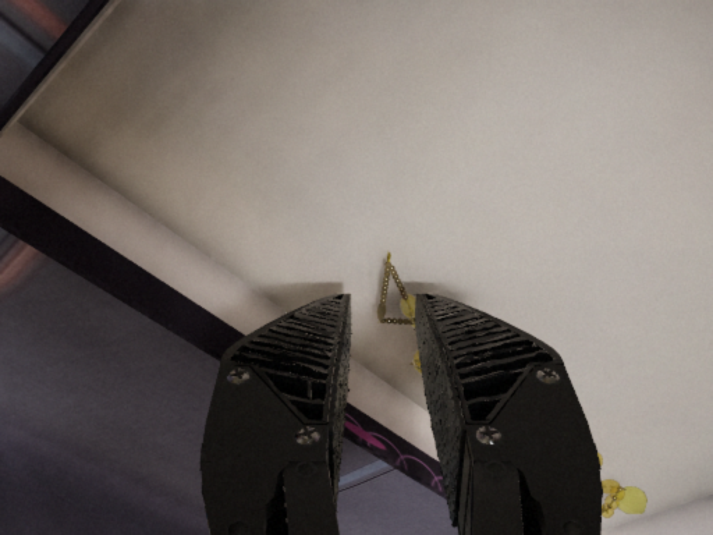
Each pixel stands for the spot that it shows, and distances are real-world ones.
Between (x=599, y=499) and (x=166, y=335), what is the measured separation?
0.156 m

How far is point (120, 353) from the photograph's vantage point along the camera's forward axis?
0.767 ft

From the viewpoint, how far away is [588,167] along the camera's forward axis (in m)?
0.178

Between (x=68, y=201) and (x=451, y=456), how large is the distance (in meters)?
0.113

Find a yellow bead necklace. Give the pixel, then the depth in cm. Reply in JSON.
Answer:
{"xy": [625, 498], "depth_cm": 28.3}

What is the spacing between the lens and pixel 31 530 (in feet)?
0.888

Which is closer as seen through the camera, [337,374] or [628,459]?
[337,374]

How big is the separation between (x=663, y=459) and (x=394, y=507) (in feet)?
0.384

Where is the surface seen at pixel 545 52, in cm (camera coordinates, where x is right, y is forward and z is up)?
(4.4, 15.6, 5.0)

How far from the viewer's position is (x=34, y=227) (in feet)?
0.526

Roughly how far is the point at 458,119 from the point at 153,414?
166mm

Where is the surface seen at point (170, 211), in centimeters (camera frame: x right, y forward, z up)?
(-5.2, 18.9, 1.6)

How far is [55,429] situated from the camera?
26.8 cm

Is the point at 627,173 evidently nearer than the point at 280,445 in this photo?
No

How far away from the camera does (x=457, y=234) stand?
7.66 inches

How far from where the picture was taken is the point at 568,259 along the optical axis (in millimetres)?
201

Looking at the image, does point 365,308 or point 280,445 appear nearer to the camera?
point 280,445

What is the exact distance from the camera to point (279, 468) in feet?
0.392
